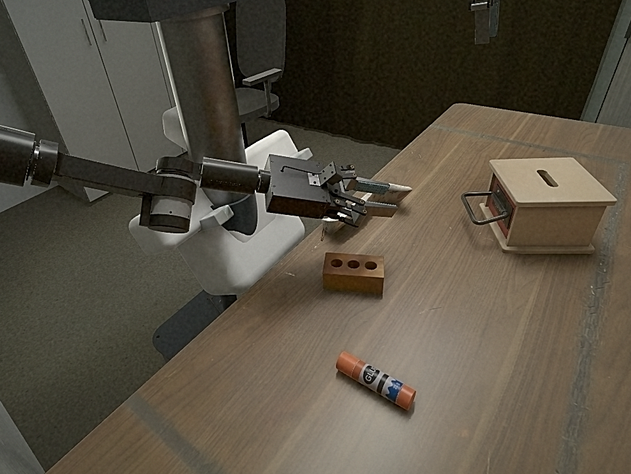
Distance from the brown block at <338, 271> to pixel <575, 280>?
Pixel <575, 280> and the brown block at <338, 271> are 38.6 cm apart.

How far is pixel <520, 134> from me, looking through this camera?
The estimated depth of pixel <520, 134> from the camera is 113.0 cm.

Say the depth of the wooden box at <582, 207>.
The distance between the lens and the wooden box at <582, 207> is 70.1 cm.

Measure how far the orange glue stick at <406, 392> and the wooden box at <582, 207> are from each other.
The direct distance between the orange glue stick at <406, 392> and the wooden box at <582, 207> works out to 44.2 cm.

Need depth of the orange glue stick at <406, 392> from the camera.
The orange glue stick at <406, 392> has a depth from the camera of 52.7 cm.

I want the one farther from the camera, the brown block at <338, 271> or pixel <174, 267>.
Of the brown block at <338, 271> and pixel <174, 267>, the one farther from the camera is pixel <174, 267>.

